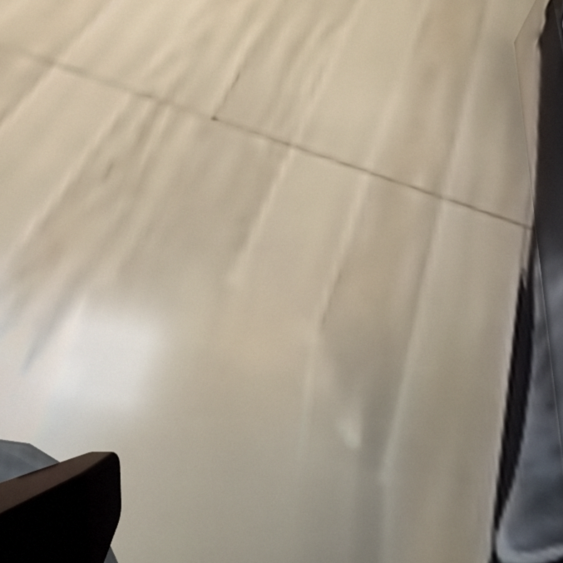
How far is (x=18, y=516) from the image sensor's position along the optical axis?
0.075 meters

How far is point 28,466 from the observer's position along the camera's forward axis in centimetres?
36.2

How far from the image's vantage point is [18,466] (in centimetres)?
36.0

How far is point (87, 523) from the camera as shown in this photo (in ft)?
0.295

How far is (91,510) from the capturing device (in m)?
0.091

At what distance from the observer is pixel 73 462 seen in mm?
94

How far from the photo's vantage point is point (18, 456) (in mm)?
365
